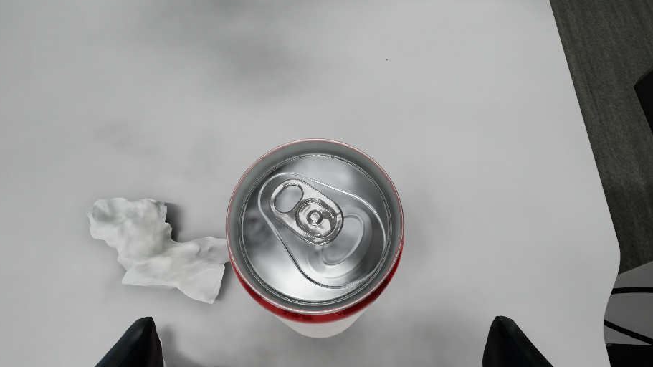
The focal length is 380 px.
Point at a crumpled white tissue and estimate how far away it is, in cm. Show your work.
Location: (123, 220)
Opposite edges: (146, 286), (164, 205)
Size in pixels = sqrt((164 - 146)**2 + (286 - 205)**2) = 83 px
Real size ~ 4.8 cm
Depth = focal length * real size / size in pixels = 380 * 4.8 / 83 = 22.0 cm
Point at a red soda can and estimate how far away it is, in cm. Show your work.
Location: (313, 236)
Opposite edges: (250, 296), (380, 165)
Size in pixels = sqrt((380 - 250)**2 + (296 - 165)**2) = 185 px
Real size ~ 5.5 cm
Depth = focal length * real size / size in pixels = 380 * 5.5 / 185 = 11.3 cm
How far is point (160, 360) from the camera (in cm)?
11.9
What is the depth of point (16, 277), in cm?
24.6
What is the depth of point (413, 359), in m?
0.22
